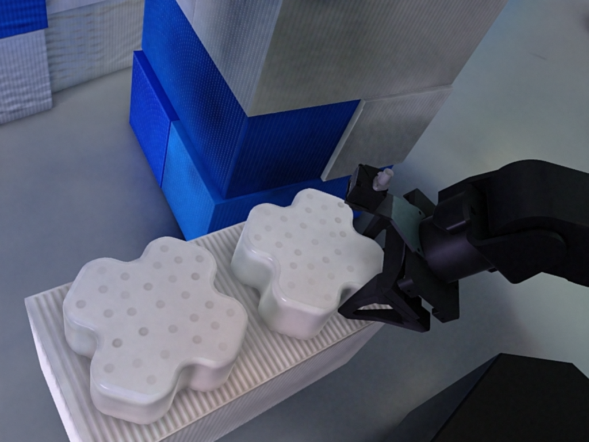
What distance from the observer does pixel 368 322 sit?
1.590 feet

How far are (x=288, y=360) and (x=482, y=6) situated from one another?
433mm

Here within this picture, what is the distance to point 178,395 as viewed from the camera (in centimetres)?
39.6

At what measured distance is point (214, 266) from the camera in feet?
1.35

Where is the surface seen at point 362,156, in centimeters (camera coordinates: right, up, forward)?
(9.4, 9.0, 71.3)

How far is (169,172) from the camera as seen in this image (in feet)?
2.53

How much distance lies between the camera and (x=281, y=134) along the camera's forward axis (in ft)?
1.94

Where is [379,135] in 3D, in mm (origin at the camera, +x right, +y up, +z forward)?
(114, 114, 689)

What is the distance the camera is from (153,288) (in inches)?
15.18

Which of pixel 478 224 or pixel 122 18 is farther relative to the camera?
pixel 122 18

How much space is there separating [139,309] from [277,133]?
284 mm

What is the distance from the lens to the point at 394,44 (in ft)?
1.80

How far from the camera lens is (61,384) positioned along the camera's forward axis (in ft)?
1.23

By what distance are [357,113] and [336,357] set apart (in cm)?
28.7

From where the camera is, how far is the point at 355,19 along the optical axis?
488 mm

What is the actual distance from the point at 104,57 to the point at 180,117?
0.988ft

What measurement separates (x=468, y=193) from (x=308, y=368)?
0.724 feet

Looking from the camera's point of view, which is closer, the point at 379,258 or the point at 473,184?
the point at 473,184

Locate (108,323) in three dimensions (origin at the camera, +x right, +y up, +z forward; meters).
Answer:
(-0.130, -0.072, 0.360)

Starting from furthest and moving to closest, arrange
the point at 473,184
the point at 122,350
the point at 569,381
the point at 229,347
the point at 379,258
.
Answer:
the point at 569,381 → the point at 379,258 → the point at 473,184 → the point at 229,347 → the point at 122,350

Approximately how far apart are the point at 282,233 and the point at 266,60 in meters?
0.16

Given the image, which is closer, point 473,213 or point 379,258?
point 473,213

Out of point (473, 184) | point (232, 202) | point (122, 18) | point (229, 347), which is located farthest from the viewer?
point (122, 18)
